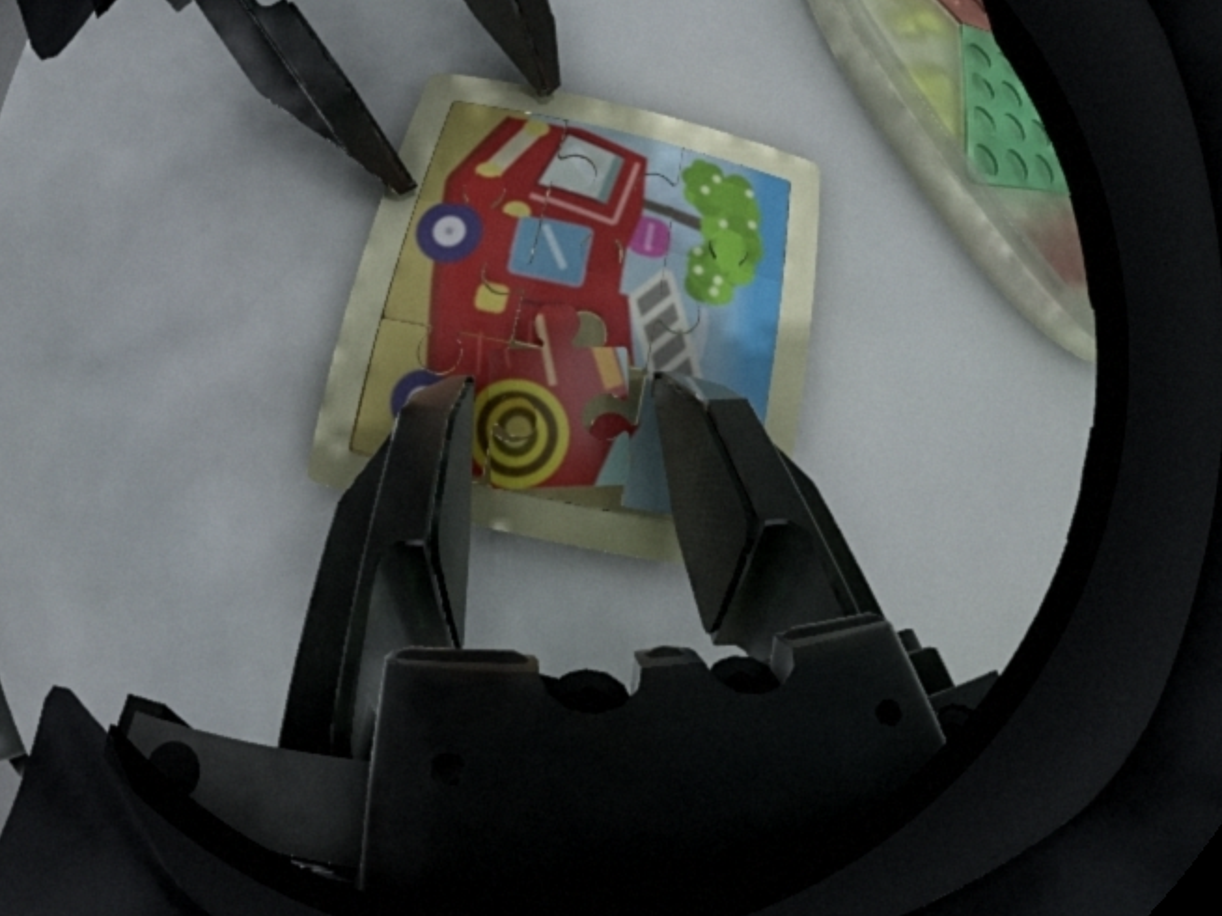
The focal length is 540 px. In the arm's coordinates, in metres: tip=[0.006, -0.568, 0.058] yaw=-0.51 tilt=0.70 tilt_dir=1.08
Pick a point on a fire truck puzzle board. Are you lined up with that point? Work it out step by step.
Fire truck puzzle board: pixel (362, 323)
Going straight down, the gripper lands at: (565, 390)
Offset right in the image ≈ -0.046 m
Offset up in the image ≈ 0.016 m
Image right, in the arm's axes = (cos(yaw), sin(yaw)) = (cos(-0.51), sin(-0.51)) = (0.873, -0.488)
Image up, in the arm's axes = (-sin(yaw), cos(yaw)) = (0.488, 0.873)
Move = offset right * image right + offset up * image up = -0.046 * (0.873, -0.488) + 0.016 * (0.488, 0.873) = (-0.032, 0.036) m
Goal = tip + move = (0.006, -0.568) + (-0.032, 0.036) = (-0.026, -0.532) m
Length of the move = sqrt((-0.032)^2 + 0.036^2) = 0.048 m
Lined up (within 0.02 m)? 0.048 >= 0.02, so no
